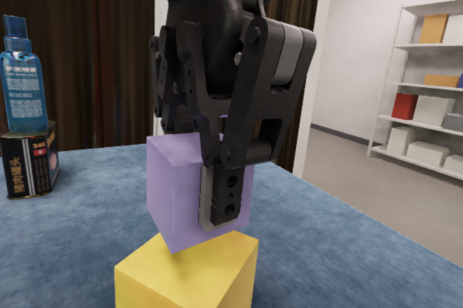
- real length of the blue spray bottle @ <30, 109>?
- 4 in.
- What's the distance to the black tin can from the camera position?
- 12 in.
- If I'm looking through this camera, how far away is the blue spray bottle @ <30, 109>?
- 12 in.
